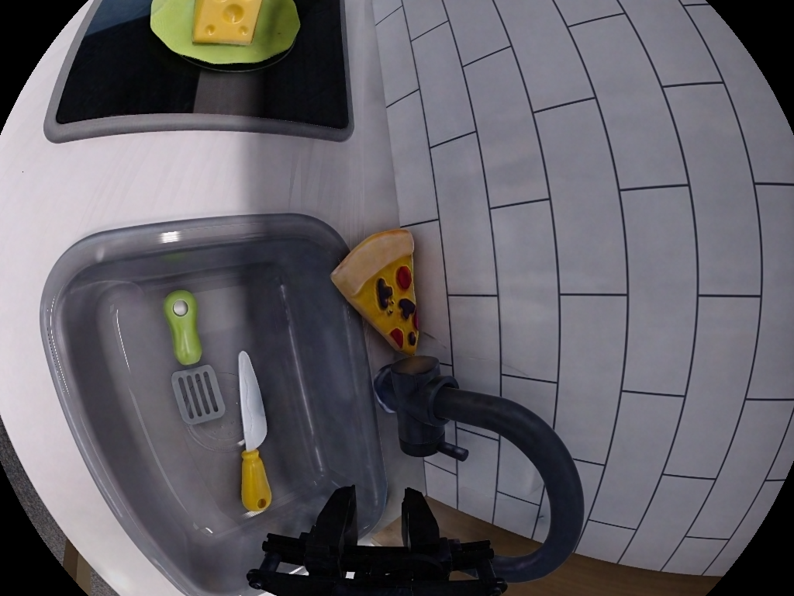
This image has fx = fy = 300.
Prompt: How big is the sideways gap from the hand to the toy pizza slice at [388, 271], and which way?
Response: Right by 0.1 inches

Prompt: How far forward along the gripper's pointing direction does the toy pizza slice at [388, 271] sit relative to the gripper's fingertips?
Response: 2.1 inches

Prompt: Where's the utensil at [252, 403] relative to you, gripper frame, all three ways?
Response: Left by 3.8 inches; up by 1.3 inches; forward by 2.2 inches

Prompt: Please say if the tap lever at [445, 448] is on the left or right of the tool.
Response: Right

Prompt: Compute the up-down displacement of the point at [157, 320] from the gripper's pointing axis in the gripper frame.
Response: Up by 3.7 inches

